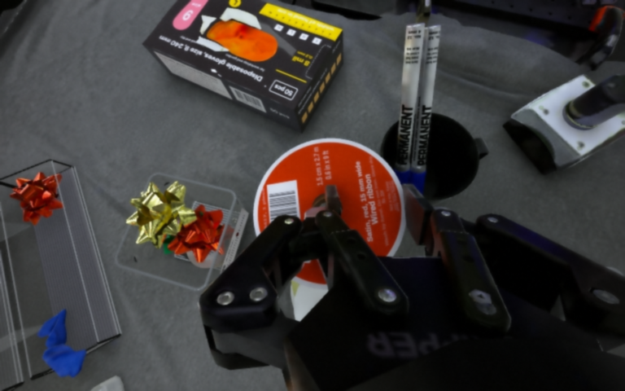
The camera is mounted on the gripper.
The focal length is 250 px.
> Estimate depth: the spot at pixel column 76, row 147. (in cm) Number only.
38.0
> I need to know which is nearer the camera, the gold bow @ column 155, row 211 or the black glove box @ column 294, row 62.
gold bow
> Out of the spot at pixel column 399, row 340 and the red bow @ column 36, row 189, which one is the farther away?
red bow @ column 36, row 189
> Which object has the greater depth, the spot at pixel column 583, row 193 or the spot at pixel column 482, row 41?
spot at pixel column 482, row 41
